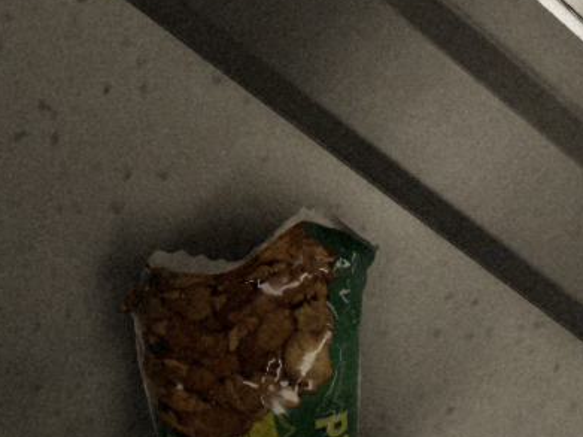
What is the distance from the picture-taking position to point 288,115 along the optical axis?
9.5cm

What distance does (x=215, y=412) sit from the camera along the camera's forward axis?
83mm

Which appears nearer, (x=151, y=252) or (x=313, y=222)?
(x=313, y=222)

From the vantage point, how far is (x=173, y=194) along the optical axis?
0.099 metres

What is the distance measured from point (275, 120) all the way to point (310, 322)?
0.133 feet

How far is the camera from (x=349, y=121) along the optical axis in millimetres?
92

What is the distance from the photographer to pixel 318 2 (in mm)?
85

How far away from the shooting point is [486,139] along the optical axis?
9.4 centimetres

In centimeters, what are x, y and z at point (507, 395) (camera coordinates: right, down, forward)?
(5.1, 4.2, 11.7)

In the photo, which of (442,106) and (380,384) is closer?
(442,106)

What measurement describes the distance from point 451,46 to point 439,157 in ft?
0.069

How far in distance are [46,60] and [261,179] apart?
0.048m

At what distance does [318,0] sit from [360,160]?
0.104 ft

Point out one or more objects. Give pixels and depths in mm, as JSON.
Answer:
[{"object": "green wrapped snack bar", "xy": [292, 373], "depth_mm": 82}]

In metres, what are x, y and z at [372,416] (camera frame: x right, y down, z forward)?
(0.019, 0.047, 0.117)

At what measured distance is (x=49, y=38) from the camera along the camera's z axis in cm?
8.9

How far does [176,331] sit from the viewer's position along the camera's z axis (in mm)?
81
